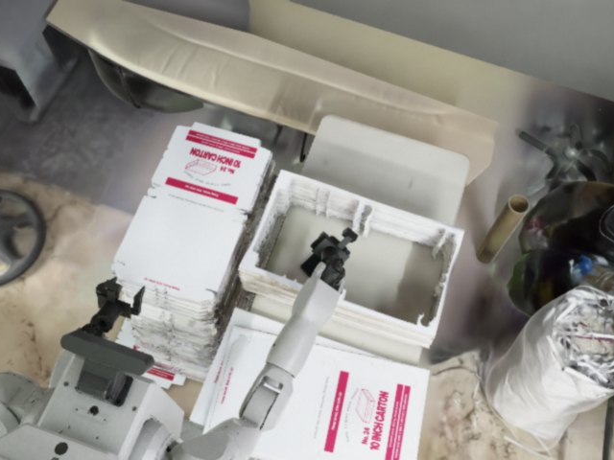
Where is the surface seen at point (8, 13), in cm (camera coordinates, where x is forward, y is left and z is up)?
(299.4, 134.8, 97.7)

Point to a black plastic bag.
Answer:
(595, 214)

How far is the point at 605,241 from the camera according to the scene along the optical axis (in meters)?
2.597

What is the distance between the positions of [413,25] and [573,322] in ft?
6.115

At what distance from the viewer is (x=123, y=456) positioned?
1.277 meters

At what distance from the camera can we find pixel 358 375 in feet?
6.777

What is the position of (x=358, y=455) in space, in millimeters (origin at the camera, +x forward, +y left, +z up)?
(1968, -155, -684)

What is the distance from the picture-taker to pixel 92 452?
47.32 inches

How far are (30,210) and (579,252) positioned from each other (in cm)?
244.1

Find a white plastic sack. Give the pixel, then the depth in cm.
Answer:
(572, 366), 224.4 cm

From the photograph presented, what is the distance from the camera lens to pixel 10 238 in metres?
2.970

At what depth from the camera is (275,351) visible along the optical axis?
1.799 metres

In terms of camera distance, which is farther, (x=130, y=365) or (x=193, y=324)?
(x=193, y=324)

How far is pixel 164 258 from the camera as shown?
208.8 cm

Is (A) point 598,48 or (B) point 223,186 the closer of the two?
(B) point 223,186

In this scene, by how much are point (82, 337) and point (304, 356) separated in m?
0.707

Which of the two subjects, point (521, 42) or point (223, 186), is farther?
point (521, 42)

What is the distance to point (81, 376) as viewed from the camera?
1.257m

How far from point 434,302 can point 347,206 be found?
43.6 cm
